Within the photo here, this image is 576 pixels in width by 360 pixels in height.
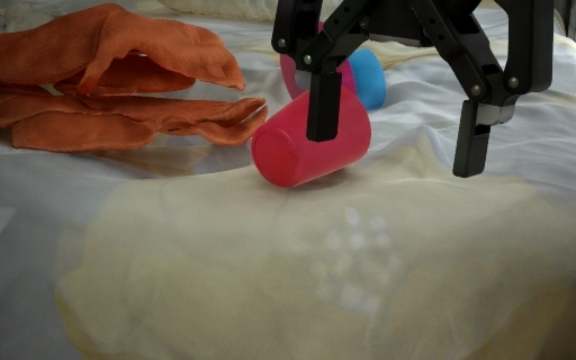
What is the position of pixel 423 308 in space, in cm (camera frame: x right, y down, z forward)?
(10.0, 9.5, 67.3)

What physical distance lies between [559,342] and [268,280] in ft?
0.724

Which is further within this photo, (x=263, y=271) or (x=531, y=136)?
(x=531, y=136)

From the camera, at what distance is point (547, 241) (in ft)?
2.239

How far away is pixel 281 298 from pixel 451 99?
50.0cm

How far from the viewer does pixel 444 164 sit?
2.767 ft

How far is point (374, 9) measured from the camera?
463 mm

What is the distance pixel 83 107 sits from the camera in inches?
37.67

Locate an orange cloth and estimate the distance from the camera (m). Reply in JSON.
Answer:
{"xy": [77, 61], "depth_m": 0.983}

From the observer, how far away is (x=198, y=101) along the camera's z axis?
3.413 ft

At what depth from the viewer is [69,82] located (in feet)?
3.328

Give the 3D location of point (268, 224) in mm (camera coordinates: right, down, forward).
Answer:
(-15, 35, 709)

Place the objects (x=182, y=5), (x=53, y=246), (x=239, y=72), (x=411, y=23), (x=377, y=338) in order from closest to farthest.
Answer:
(x=411, y=23), (x=377, y=338), (x=53, y=246), (x=239, y=72), (x=182, y=5)

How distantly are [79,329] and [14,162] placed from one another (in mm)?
161

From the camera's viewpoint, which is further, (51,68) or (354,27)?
(51,68)

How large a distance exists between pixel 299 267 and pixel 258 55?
0.708 meters

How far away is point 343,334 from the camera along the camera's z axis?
2.247 feet

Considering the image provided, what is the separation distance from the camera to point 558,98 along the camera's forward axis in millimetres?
1116
